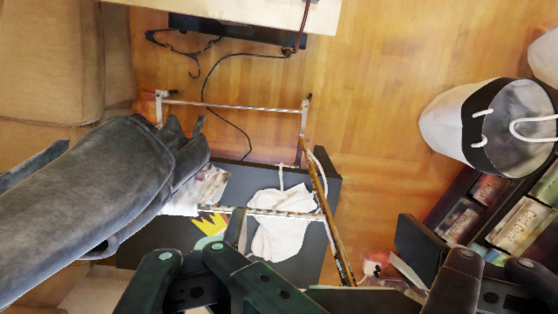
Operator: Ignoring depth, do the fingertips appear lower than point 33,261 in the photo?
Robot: No.
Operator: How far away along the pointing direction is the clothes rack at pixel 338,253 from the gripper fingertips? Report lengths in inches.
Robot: Looks like 11.7 in.
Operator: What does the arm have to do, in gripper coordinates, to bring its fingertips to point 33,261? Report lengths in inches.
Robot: In the end effector's own frame, reaching point 33,261 takes a move of 9.5 in to the left, 2.9 in down and 2.3 in forward.
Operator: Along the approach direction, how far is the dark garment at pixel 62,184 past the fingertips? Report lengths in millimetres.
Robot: The dark garment at pixel 62,184 is 140 mm ahead.
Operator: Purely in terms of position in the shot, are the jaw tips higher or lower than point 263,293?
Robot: The jaw tips are higher in the shot.
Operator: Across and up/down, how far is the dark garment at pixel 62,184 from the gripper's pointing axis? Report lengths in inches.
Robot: Shift 10.7 in to the left and 1.2 in down.
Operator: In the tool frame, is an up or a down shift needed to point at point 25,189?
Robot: To aim directly at point 25,189, the end effector must shift, in its own frame, down.
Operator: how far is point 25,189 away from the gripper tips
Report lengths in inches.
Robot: It's 12.5 in.
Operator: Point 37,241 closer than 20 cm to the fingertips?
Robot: no
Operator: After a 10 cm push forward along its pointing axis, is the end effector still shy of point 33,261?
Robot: no
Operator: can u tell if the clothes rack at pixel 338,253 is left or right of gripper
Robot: Right, that's it.
